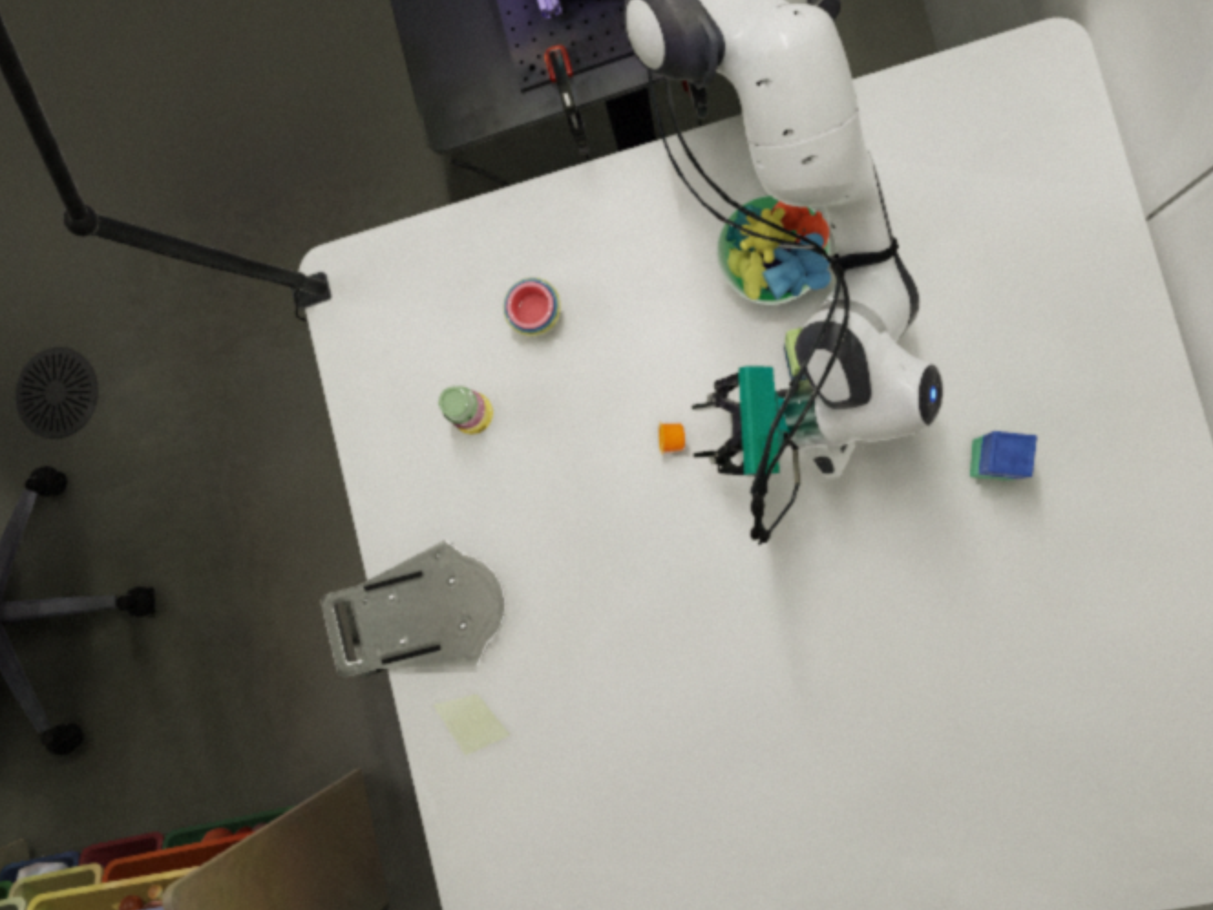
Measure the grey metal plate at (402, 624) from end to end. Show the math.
Physical size ≈ 29.0 cm
Edges: (323, 617), (507, 599)
Size in pixels = sqrt((507 - 323)^2 + (617 - 599)^2) = 185 px
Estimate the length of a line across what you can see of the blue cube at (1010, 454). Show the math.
Physical size ≈ 6.4 cm
Edges: (981, 452), (1033, 457)
Size in pixels = sqrt((1033 - 981)^2 + (457 - 452)^2) = 52 px
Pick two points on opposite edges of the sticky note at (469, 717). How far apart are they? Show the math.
Physical size ≈ 8.3 cm
Edges: (457, 698), (487, 745)
Size in pixels = sqrt((487 - 457)^2 + (745 - 698)^2) = 56 px
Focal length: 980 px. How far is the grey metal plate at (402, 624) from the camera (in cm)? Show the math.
Distance from the camera = focal length * physical size / size in pixels = 980 * 29.0 / 185 = 153.6 cm
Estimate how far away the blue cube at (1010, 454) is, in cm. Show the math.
Distance from the camera = focal length * physical size / size in pixels = 980 * 6.4 / 52 = 120.6 cm
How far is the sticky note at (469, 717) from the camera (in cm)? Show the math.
Distance from the camera = focal length * physical size / size in pixels = 980 * 8.3 / 56 = 145.3 cm
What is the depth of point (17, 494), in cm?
231.5
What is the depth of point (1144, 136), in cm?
129.9
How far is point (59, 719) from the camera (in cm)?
226.7
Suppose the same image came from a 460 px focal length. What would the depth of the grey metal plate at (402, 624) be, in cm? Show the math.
Distance from the camera = focal length * physical size / size in pixels = 460 * 29.0 / 185 = 72.1 cm
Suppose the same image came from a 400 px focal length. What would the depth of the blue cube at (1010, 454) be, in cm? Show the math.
Distance from the camera = focal length * physical size / size in pixels = 400 * 6.4 / 52 = 49.2 cm
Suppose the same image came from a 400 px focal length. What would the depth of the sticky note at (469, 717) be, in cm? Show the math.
Distance from the camera = focal length * physical size / size in pixels = 400 * 8.3 / 56 = 59.3 cm
